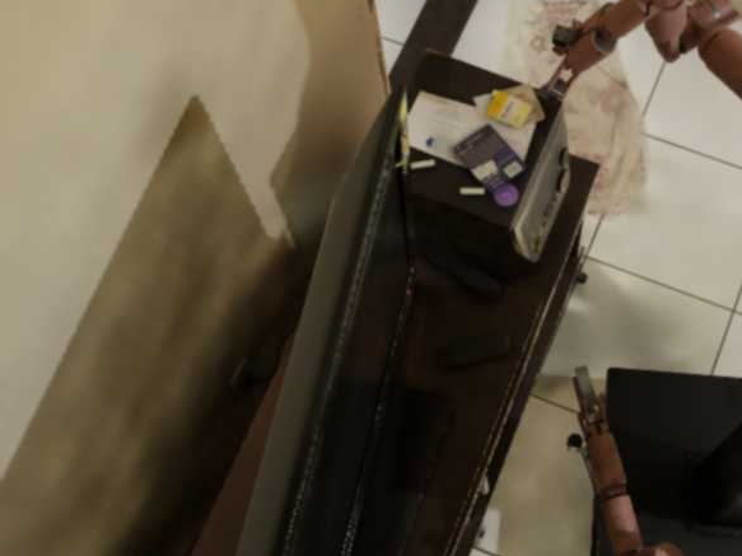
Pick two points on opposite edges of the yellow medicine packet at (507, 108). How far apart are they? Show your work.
True span: about 7.1 cm
Edge pixels: (492, 101), (526, 117)
Apparent span = sqrt((526 - 492)^2 + (117 - 101)^2) = 38 px
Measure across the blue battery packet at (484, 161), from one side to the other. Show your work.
True span: about 8.5 cm
Edge pixels: (472, 172), (506, 143)
Apparent span = sqrt((506 - 472)^2 + (172 - 143)^2) = 45 px
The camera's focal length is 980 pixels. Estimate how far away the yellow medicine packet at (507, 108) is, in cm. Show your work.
Depth = focal length * true span / apparent span = 980 * 7.1 / 38 = 183.1 cm
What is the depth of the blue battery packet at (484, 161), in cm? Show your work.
Depth = focal length * true span / apparent span = 980 * 8.5 / 45 = 185.1 cm
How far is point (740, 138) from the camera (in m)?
2.851
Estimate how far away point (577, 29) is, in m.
1.596
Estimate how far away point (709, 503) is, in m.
2.049
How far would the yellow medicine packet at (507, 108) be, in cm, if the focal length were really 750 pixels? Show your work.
Depth = focal length * true span / apparent span = 750 * 7.1 / 38 = 140.1 cm
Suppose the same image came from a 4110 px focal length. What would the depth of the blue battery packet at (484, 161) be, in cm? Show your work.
Depth = focal length * true span / apparent span = 4110 * 8.5 / 45 = 776.3 cm
